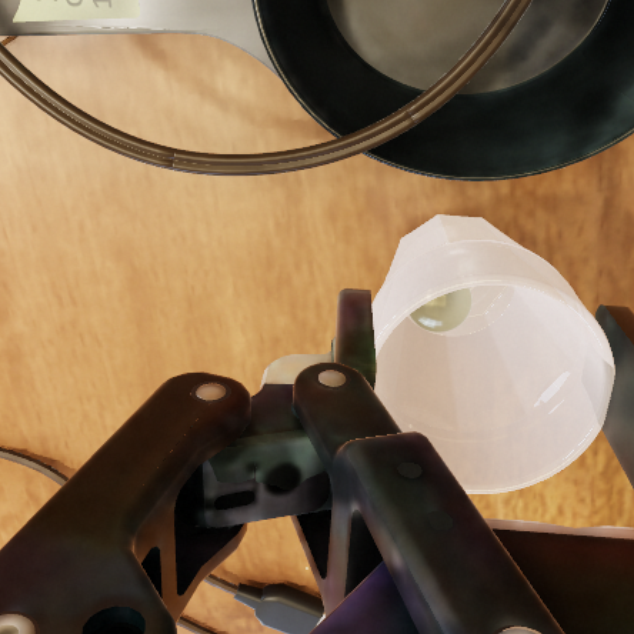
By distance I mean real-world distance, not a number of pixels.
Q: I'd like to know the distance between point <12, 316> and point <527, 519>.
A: 0.170 metres
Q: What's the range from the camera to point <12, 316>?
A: 0.227 metres
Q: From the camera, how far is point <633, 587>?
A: 0.089 metres
